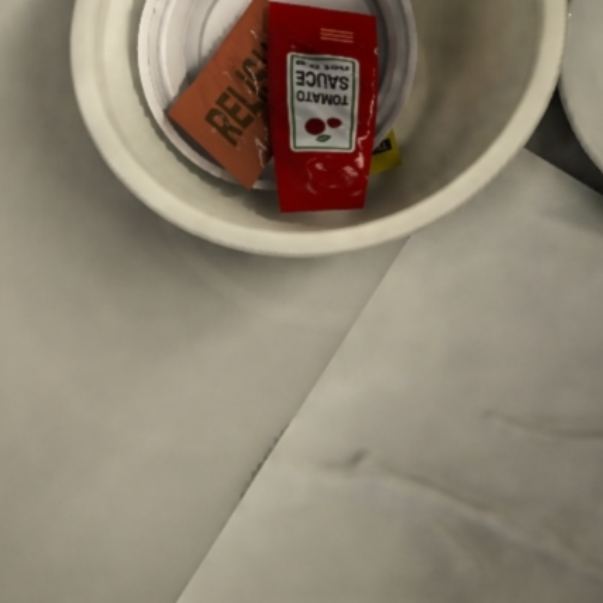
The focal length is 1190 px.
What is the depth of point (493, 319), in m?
0.384
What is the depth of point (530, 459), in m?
0.368
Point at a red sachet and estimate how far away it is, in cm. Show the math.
Location: (328, 124)
Edge pixels: (322, 8), (322, 210)
Apparent size = 210 - 8 = 202 px
True size ≈ 6.7 cm
Depth = focal length * true size / apparent size = 1190 * 6.7 / 202 = 39.5 cm
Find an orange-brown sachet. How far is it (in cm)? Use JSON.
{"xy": [216, 114], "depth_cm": 39.5}
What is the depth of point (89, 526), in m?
0.392
